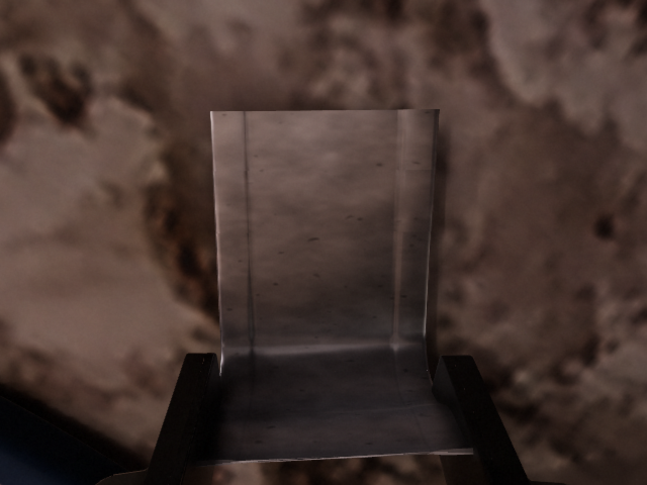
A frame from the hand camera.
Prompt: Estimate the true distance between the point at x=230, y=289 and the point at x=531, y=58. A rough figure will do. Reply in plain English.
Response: Straight line: 10 centimetres.

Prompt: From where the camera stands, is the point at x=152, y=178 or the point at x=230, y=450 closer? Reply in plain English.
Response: The point at x=230, y=450.

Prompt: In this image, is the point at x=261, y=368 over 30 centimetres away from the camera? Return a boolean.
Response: False

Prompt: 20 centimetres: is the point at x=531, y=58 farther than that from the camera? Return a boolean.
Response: False

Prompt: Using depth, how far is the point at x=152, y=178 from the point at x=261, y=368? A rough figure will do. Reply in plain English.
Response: Roughly 6 centimetres.

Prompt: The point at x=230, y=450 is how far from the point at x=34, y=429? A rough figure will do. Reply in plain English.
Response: Estimated: 6 centimetres.

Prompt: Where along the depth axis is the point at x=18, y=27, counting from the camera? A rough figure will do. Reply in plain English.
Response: The camera is 10 centimetres from the point at x=18, y=27.

